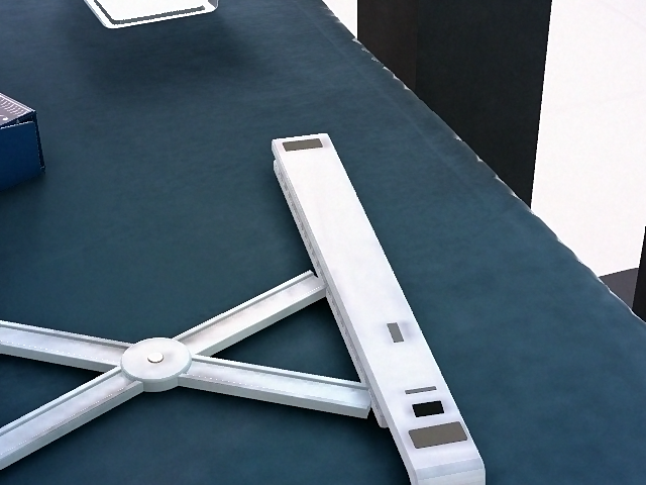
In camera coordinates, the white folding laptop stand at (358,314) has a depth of 517 mm.
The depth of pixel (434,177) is 657 mm.
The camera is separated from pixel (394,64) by 1160 mm.
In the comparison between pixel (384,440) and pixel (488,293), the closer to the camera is pixel (384,440).
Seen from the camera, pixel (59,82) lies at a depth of 762 mm.
